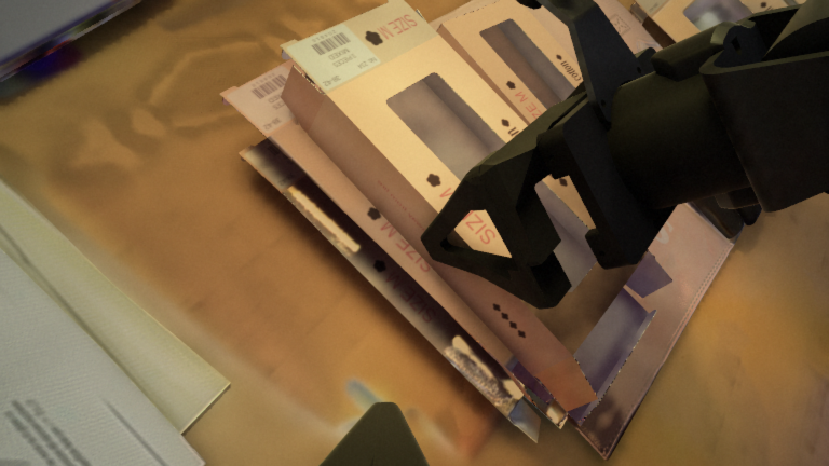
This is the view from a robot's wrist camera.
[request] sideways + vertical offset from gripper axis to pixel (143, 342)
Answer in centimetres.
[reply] Left 12 centimeters, down 8 centimeters.
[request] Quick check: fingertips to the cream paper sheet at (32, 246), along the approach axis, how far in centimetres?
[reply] Around 18 centimeters.
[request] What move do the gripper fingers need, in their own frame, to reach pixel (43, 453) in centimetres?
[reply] Left 15 centimeters, down 10 centimeters, forward 11 centimeters.
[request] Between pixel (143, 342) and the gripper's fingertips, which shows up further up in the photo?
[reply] Pixel (143, 342).
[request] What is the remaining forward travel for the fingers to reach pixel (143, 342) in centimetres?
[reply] Around 16 centimeters.
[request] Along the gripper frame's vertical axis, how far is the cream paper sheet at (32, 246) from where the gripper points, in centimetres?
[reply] Down 3 centimeters.
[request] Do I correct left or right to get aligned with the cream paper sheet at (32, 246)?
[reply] Left.
